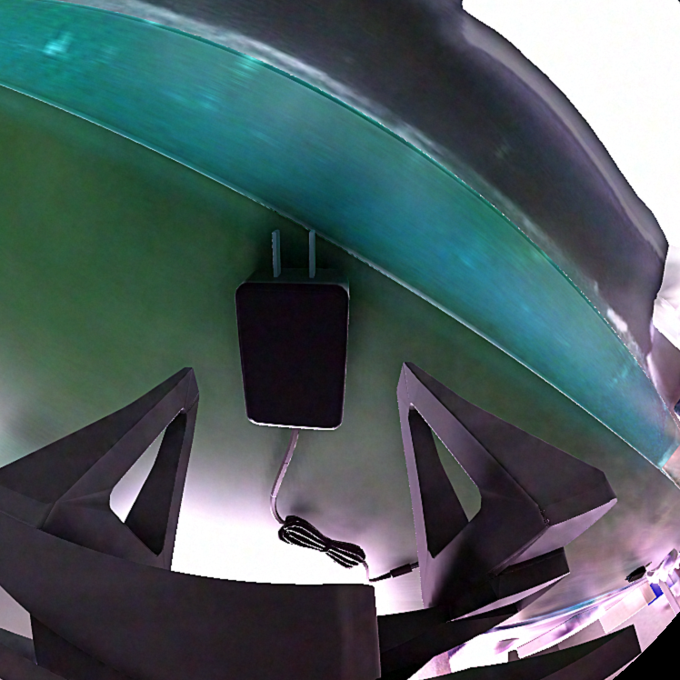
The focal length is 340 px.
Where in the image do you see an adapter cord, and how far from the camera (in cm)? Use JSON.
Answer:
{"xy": [336, 551], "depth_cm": 19.7}

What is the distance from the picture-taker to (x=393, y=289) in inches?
5.49

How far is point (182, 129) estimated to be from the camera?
0.09 meters

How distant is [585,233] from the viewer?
130mm

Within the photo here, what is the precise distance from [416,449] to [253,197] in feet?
0.33

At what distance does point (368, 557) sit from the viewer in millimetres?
237

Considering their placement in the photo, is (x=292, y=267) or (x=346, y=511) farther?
(x=346, y=511)

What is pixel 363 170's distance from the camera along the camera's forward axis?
0.11 meters

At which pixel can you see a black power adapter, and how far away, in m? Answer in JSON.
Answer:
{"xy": [291, 369], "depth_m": 0.121}

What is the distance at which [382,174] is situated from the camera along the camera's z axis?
0.359ft

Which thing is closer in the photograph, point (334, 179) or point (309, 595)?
point (309, 595)

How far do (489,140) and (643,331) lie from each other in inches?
6.55

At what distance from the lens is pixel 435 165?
0.360 feet

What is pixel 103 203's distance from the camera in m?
0.11

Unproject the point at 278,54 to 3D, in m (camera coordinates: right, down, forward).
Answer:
(-0.018, -0.099, 0.088)

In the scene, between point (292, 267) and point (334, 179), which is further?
point (292, 267)

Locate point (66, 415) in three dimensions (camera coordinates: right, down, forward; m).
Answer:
(-0.160, 0.051, 0.155)

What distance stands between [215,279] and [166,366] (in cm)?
5.1

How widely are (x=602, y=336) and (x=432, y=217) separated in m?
0.13
